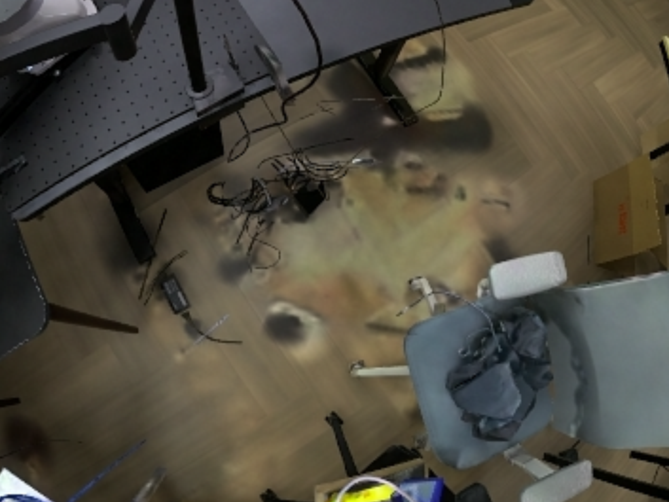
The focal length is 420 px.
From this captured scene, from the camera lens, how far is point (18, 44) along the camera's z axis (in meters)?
0.28

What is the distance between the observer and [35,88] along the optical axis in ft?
2.07

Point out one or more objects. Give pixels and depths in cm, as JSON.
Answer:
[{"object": "grey chair", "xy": [645, 370], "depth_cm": 87.8}, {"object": "crumpled dark fabric", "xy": [506, 389], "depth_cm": 98.0}]

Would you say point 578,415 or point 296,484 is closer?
point 578,415

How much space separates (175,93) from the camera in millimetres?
710

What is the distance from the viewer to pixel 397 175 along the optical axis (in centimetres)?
175.0

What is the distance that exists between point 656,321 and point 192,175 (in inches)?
64.58

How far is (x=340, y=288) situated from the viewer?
5.282 ft

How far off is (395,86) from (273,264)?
0.97 m

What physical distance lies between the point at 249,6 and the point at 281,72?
22.3 cm

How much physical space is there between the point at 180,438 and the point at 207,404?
0.568 feet

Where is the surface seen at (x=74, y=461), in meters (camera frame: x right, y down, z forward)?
(-1.007, 0.823, 1.279)

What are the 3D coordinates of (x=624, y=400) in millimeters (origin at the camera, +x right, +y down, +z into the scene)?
(817, 423, 939)

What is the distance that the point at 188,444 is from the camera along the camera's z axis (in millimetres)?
1388

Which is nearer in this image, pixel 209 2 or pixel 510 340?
pixel 209 2

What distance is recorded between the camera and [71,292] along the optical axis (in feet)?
4.62

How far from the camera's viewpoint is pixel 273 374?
1501 mm

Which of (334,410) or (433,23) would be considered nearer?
(433,23)
